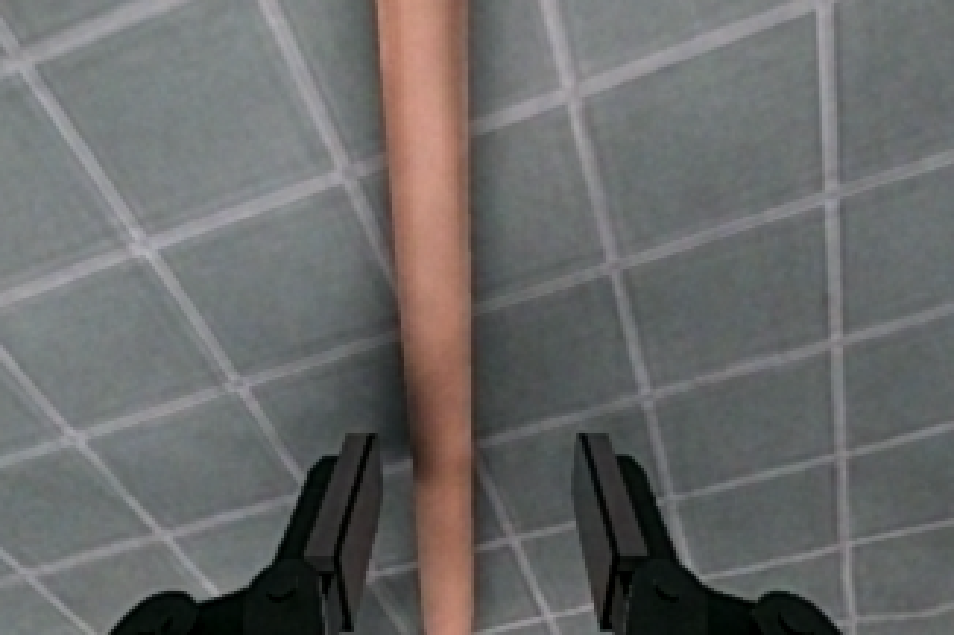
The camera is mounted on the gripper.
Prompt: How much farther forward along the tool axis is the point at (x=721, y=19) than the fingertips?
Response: 17 mm.

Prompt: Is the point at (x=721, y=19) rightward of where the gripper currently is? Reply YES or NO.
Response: YES.

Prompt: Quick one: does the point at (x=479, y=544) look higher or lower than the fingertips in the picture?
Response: Lower.

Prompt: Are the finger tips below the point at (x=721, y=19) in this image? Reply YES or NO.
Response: YES.

